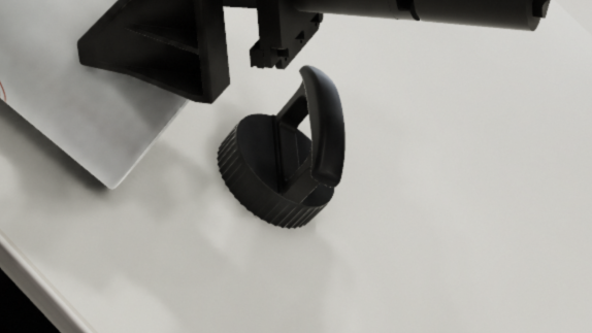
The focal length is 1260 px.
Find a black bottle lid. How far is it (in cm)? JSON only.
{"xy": [297, 192], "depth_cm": 68.8}
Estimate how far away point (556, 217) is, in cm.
90.7
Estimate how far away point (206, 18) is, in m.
0.525
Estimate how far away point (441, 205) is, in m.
0.825
